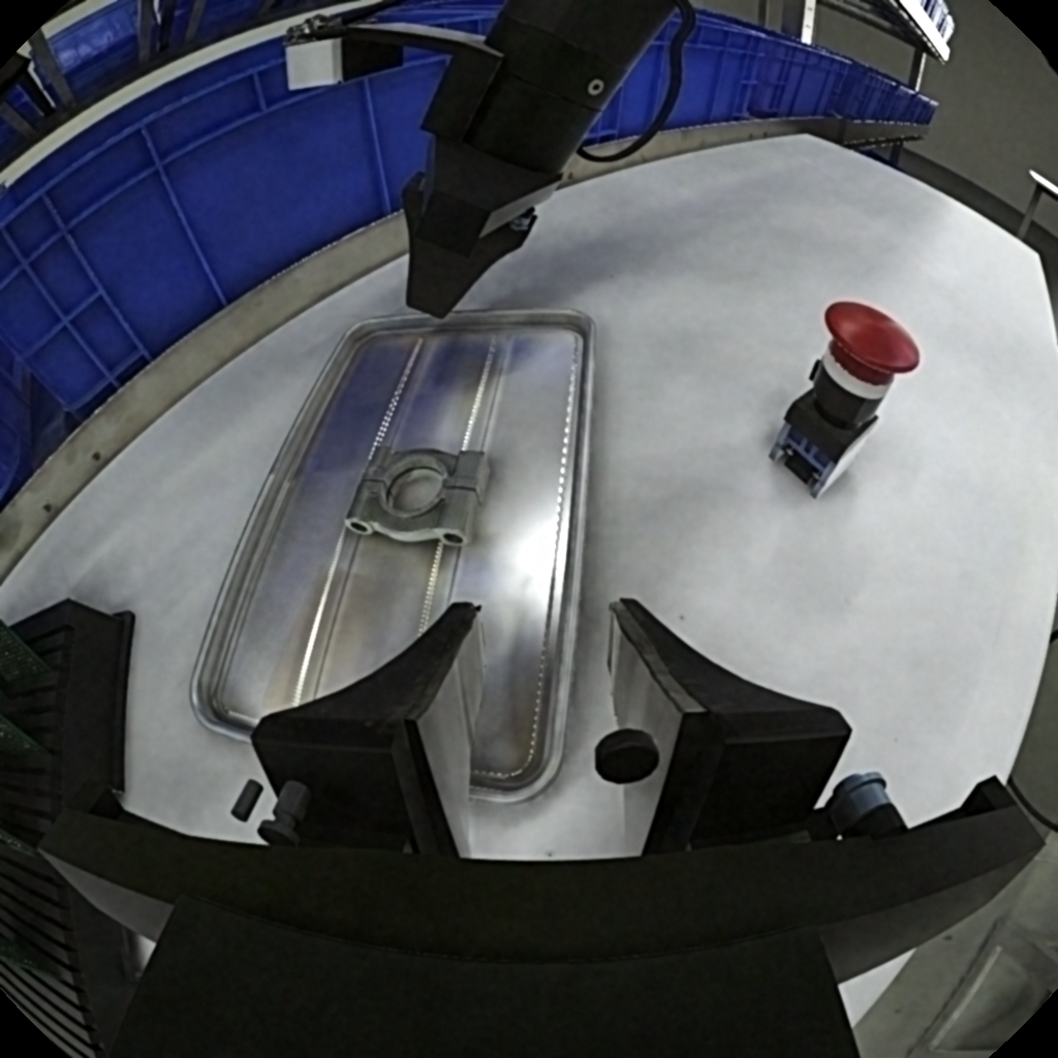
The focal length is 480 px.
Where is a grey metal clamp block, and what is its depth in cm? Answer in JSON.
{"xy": [453, 508], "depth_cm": 17.6}
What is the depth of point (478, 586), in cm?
17.4
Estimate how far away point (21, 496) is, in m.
0.198
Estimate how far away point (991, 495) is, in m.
0.173
